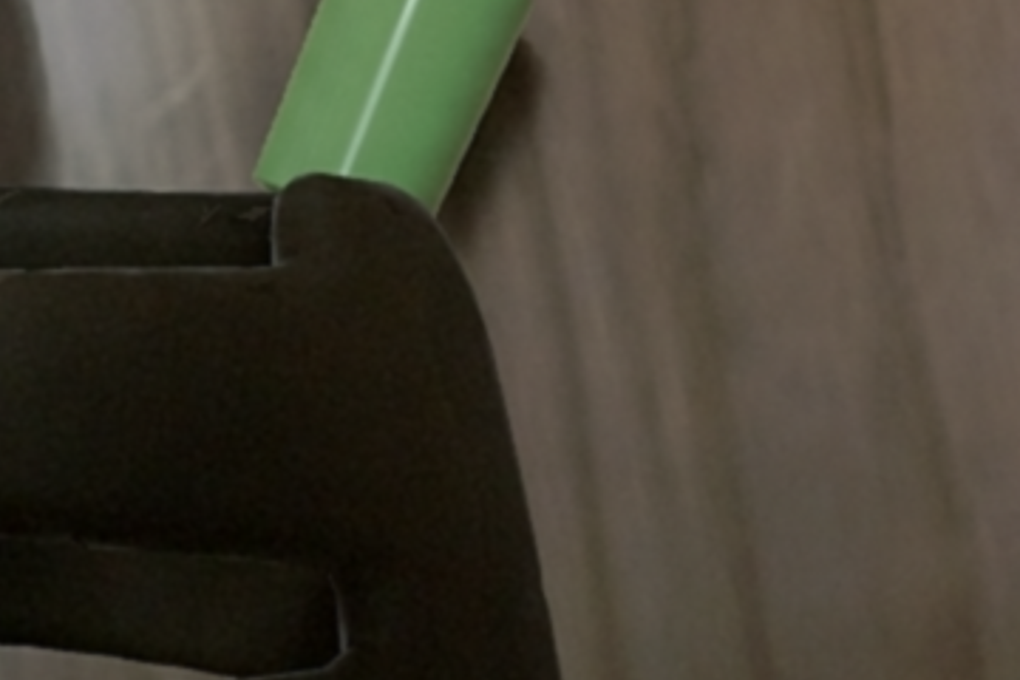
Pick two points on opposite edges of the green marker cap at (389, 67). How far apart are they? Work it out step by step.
True size: about 1.7 cm
Opposite edges: (306, 35), (486, 105)
Size in the image = sqrt((486 - 306)^2 + (105 - 35)^2) = 193 px
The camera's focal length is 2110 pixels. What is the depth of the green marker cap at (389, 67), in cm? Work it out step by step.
Distance = focal length * true size / size in the image = 2110 * 1.7 / 193 = 18.6 cm
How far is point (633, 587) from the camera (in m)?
0.186
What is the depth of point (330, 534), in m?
0.065
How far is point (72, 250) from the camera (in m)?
0.084
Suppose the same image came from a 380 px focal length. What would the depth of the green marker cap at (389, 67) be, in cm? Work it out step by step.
Distance = focal length * true size / size in the image = 380 * 1.7 / 193 = 3.3 cm
